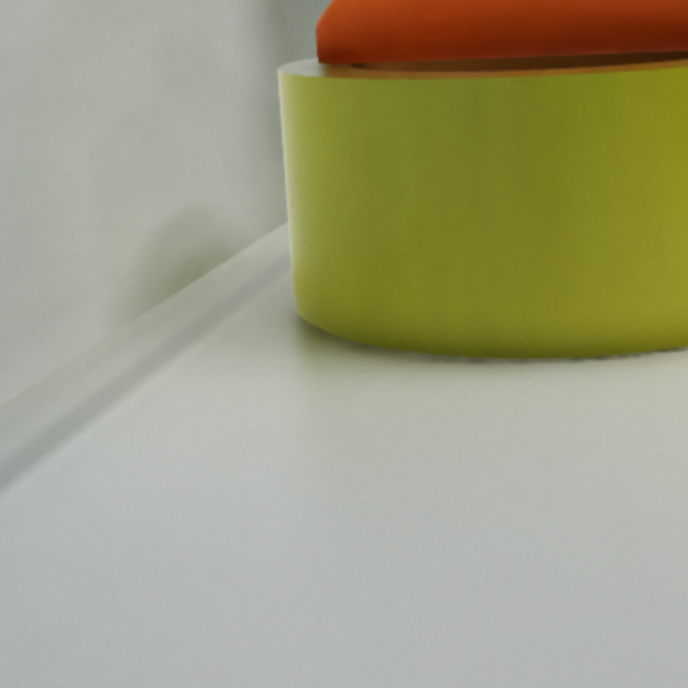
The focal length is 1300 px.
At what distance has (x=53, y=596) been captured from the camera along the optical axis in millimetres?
143

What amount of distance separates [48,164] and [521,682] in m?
0.131

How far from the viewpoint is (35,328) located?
0.706ft

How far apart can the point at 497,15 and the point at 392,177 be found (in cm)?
4.4

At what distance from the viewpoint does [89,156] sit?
230 mm

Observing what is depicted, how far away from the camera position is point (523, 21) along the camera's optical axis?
0.753ft

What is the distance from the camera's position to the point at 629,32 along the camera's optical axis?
22.6 centimetres

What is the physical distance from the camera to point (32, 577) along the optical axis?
148 millimetres

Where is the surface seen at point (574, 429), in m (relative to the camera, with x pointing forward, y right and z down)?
(0.177, 0.031, 0.011)

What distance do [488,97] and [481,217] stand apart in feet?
0.062

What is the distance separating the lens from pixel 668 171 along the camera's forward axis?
0.198m

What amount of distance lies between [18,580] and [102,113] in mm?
109

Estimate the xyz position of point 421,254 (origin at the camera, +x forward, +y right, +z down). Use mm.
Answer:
(209, 12, -14)

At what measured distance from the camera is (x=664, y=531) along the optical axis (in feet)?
0.475

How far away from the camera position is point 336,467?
171 millimetres

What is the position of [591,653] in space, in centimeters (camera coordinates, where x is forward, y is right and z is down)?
(12.2, 2.3, 2.8)
